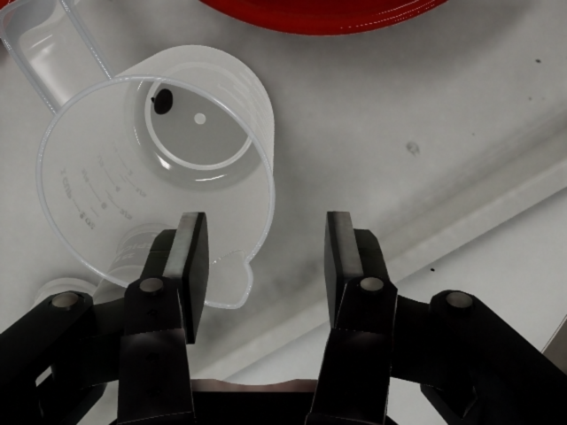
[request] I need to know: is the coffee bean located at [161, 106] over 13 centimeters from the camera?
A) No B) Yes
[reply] B) Yes
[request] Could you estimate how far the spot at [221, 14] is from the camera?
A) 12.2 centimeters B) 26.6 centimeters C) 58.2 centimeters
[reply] B) 26.6 centimeters
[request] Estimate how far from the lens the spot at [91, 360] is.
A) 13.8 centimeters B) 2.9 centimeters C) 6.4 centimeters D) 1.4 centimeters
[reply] A) 13.8 centimeters
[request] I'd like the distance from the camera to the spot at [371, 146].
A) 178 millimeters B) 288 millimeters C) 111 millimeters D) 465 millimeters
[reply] B) 288 millimeters
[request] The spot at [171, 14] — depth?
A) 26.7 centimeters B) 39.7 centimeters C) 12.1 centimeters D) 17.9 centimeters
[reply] A) 26.7 centimeters
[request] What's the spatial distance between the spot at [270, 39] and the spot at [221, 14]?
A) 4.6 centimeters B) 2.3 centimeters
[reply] B) 2.3 centimeters
